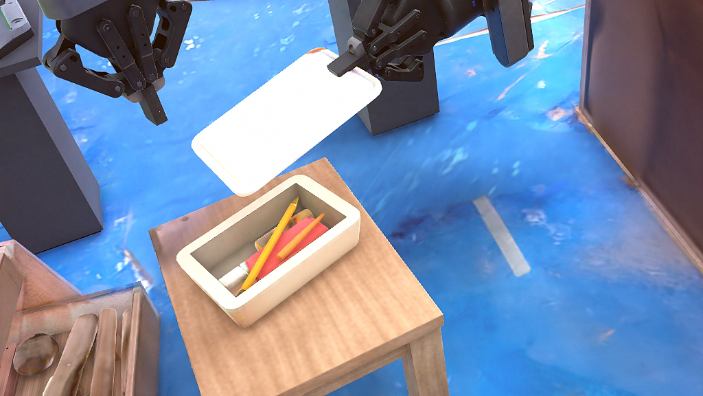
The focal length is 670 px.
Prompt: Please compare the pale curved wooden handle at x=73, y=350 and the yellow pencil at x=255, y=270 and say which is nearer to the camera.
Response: The yellow pencil

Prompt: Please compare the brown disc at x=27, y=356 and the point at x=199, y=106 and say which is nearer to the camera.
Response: The brown disc at x=27, y=356

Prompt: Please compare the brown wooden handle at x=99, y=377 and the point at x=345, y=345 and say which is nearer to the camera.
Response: The point at x=345, y=345

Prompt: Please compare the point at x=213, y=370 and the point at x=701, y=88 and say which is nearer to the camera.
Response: The point at x=213, y=370

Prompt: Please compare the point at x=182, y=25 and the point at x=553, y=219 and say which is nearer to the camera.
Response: The point at x=182, y=25

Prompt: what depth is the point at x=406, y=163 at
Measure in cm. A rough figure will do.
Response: Around 113 cm

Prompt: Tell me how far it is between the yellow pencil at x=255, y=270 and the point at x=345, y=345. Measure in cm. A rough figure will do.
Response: Around 12 cm

